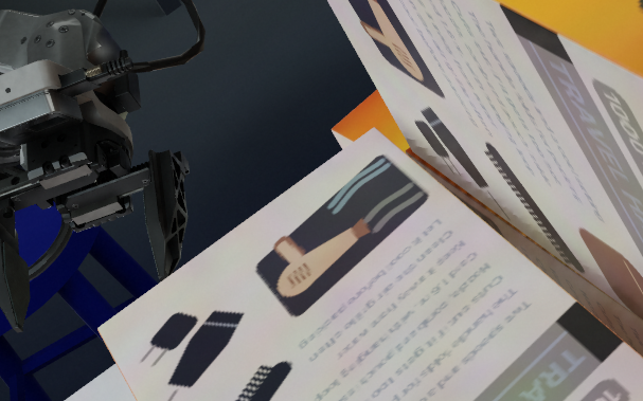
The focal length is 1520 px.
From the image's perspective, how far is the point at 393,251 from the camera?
17.44 inches

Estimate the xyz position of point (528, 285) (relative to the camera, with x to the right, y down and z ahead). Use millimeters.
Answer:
(55, 22, 404)

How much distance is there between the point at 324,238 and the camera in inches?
18.28

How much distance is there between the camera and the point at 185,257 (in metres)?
2.561

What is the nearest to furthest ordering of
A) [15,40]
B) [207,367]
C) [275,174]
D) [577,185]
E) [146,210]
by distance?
[577,185]
[207,367]
[146,210]
[15,40]
[275,174]

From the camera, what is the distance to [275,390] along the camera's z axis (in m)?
0.421

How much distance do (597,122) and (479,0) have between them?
3.9 cm

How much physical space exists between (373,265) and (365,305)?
0.017m

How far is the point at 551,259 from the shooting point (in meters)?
0.439

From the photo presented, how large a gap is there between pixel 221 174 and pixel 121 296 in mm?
299

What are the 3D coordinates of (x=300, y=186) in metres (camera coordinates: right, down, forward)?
(-0.007, -0.004, 0.492)

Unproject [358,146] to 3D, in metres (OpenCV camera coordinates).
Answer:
(0.012, -0.017, 0.494)

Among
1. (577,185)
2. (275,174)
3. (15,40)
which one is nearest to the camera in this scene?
(577,185)

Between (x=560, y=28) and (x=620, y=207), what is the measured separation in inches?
2.26

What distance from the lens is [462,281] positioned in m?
0.418

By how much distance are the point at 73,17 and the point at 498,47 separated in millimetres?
579

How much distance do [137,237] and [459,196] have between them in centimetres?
223.5

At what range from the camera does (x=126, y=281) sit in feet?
6.949

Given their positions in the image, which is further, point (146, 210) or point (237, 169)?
point (237, 169)

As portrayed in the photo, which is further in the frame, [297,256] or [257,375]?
[297,256]

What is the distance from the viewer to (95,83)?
0.807m

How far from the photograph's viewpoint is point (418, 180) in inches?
18.24

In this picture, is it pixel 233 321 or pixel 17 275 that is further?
pixel 17 275
